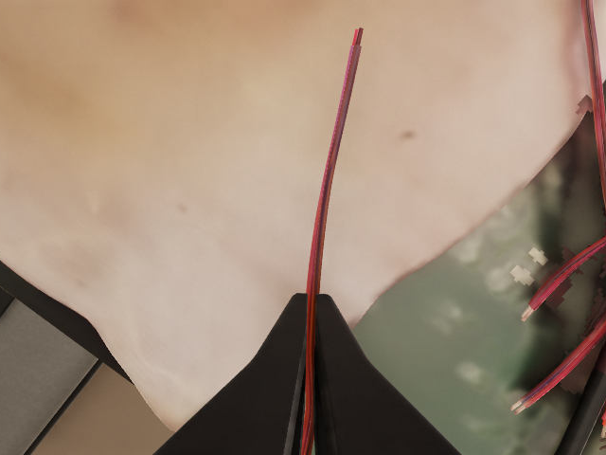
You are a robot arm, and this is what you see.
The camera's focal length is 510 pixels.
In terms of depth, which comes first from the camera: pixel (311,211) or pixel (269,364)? pixel (269,364)
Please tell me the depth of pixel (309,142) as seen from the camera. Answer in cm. 14.8
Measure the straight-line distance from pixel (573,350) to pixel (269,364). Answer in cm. 12.2
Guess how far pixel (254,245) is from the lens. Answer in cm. 15.4
